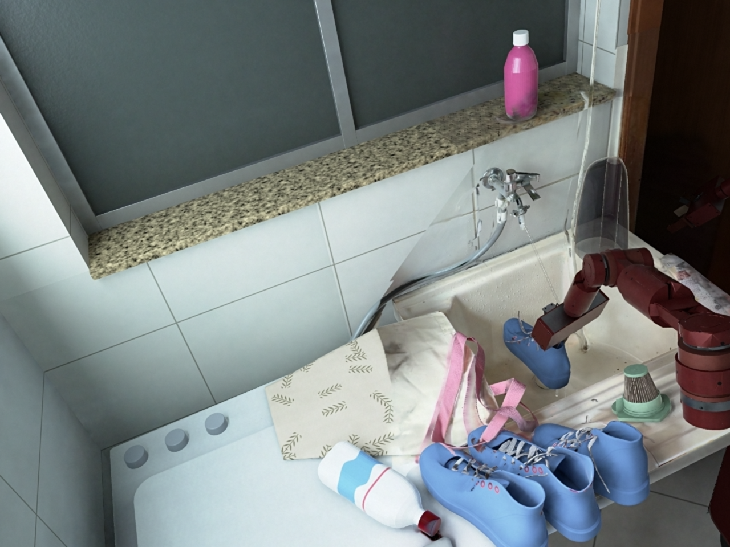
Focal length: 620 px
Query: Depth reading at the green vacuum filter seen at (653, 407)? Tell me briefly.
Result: About 110.1 cm.
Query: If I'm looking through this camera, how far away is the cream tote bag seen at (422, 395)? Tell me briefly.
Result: I'd say 118.0 cm.
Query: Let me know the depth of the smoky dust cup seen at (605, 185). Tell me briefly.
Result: Close to 126.7 cm.
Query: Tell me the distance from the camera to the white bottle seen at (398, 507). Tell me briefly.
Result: The depth is 96.0 cm.
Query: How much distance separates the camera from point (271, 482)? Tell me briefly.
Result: Somewhere near 109.5 cm.
